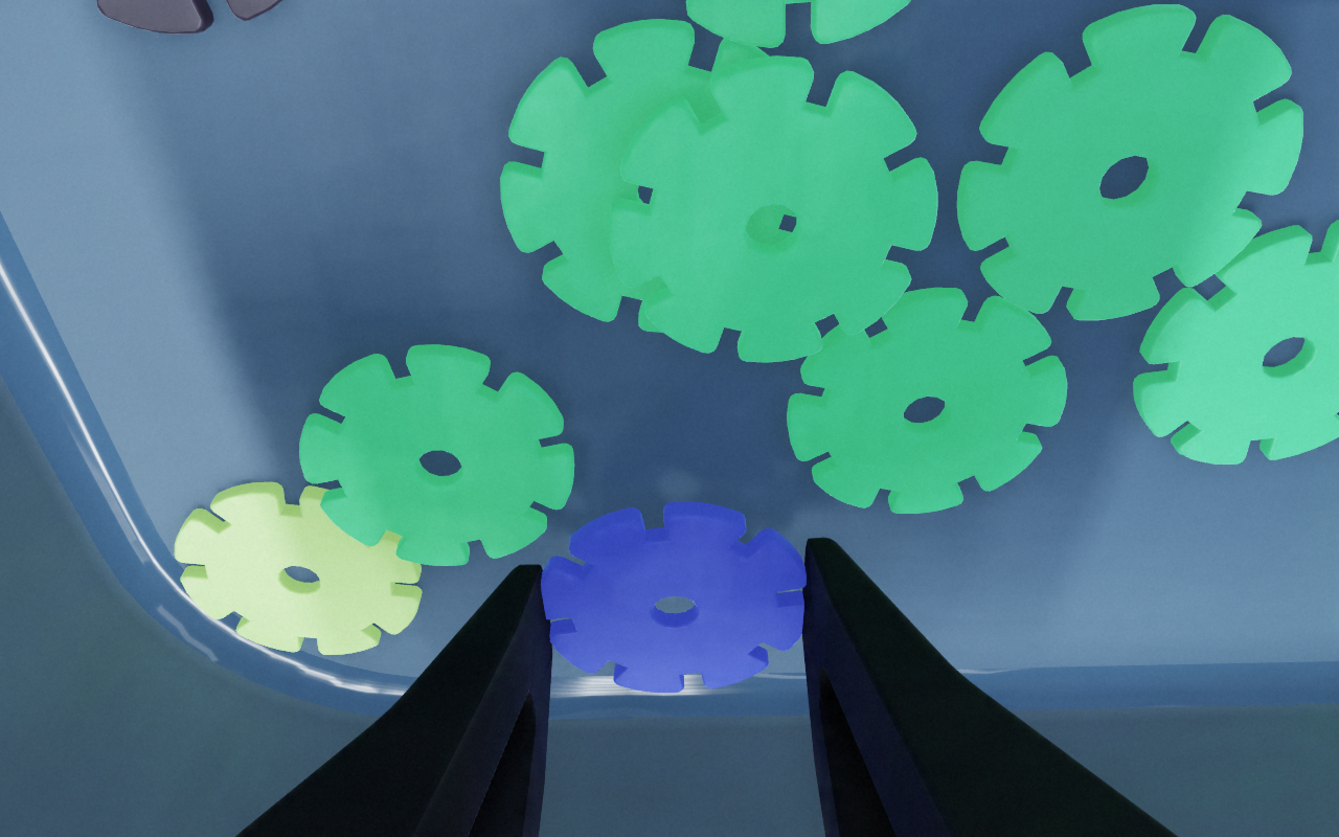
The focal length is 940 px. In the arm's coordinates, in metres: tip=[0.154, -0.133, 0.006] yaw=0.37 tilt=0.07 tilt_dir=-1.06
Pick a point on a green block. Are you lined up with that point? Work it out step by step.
Green block: pixel (865, 443)
Where the gripper would land: (672, 510)
Error right in the picture ≈ 0.024 m
Error up in the picture ≈ 0.013 m
Picture right, in the arm's axes = (cos(yaw), sin(yaw)) = (cos(0.37), sin(0.37)) = (0.932, 0.362)
Picture up, in the arm's axes = (-sin(yaw), cos(yaw)) = (-0.362, 0.932)
Move = error right × picture right + error up × picture up = 0.024 × (0.932, 0.362) + 0.013 × (-0.362, 0.932) = (0.018, 0.021) m
Goal = tip + move = (0.154, -0.133) + (0.018, 0.021) = (0.172, -0.112) m
Length of the move = √(0.018² + 0.021²) = 0.028 m
Lined up (within 0.02 m)? 0.028 ≥ 0.02, so no
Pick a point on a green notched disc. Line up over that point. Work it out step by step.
Green notched disc: pixel (326, 451)
Where the gripper would land: (672, 510)
Error right in the picture ≈ -0.041 m
Error up in the picture ≈ 0.015 m
Picture right, in the arm's axes = (cos(yaw), sin(yaw)) = (cos(0.37), sin(0.37)) = (0.932, 0.362)
Picture up, in the arm's axes = (-sin(yaw), cos(yaw)) = (-0.362, 0.932)
Move = error right × picture right + error up × picture up = -0.041 × (0.932, 0.362) + 0.015 × (-0.362, 0.932) = (-0.044, -0.001) m
Goal = tip + move = (0.154, -0.133) + (-0.044, -0.001) = (0.110, -0.134) m
Length of the move = √((-0.044)² + (-0.001)²) = 0.044 m
Lined up already (within 0.02 m)? 0.044 ≥ 0.02, so no
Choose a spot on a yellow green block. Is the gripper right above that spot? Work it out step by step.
Yellow green block: pixel (347, 589)
Where the gripper would land: (672, 510)
Error right in the picture ≈ -0.045 m
Error up in the picture ≈ -0.011 m
Picture right, in the arm's axes = (cos(yaw), sin(yaw)) = (cos(0.37), sin(0.37)) = (0.932, 0.362)
Picture up, in the arm's axes = (-sin(yaw), cos(yaw)) = (-0.362, 0.932)
Move = error right × picture right + error up × picture up = -0.045 × (0.932, 0.362) + (-0.011) × (-0.362, 0.932) = (-0.038, -0.027) m
Goal = tip + move = (0.154, -0.133) + (-0.038, -0.027) = (0.116, -0.160) m
Length of the move = √((-0.038)² + (-0.027)²) = 0.047 m
Lined up (within 0.02 m)? 0.047 ≥ 0.02, so no
